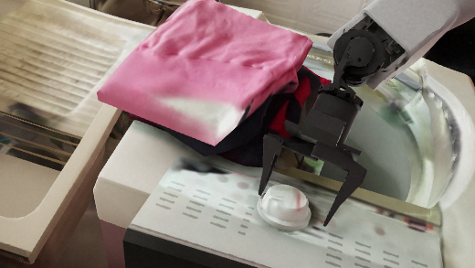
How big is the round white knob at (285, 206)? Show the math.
Physical size ≈ 6.9 cm
Opposite edges: (259, 198), (310, 215)
Size in the image = sqrt((310 - 259)^2 + (215 - 198)^2) = 54 px
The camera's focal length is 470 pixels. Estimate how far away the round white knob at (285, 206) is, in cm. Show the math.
Depth = focal length * physical size / size in the image = 470 * 6.9 / 54 = 60.1 cm
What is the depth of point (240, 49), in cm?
70.5
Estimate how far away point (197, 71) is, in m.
0.648
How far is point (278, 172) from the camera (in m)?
0.682
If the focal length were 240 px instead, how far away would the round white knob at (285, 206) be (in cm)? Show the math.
Depth = focal length * physical size / size in the image = 240 * 6.9 / 54 = 30.7 cm
